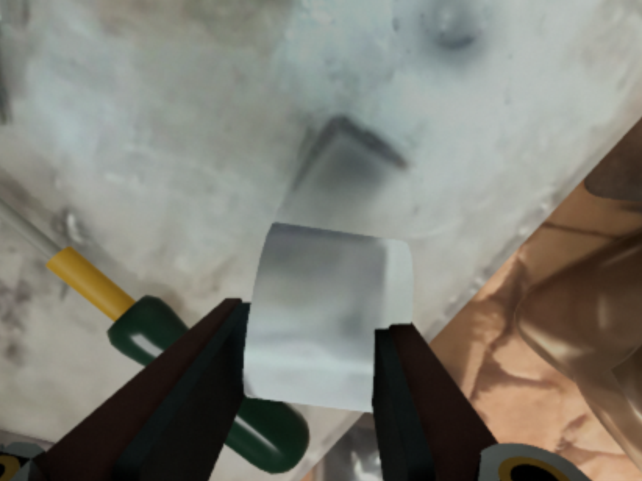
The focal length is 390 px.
The physical width of the small silvery block @ (x=322, y=358) comes out to 1 inch.
The small silvery block @ (x=322, y=358) is at a depth of 3 inches.
The Euclidean distance from the green handled screwdriver @ (x=156, y=328) to the brown jug @ (x=599, y=319) measures 18 inches.
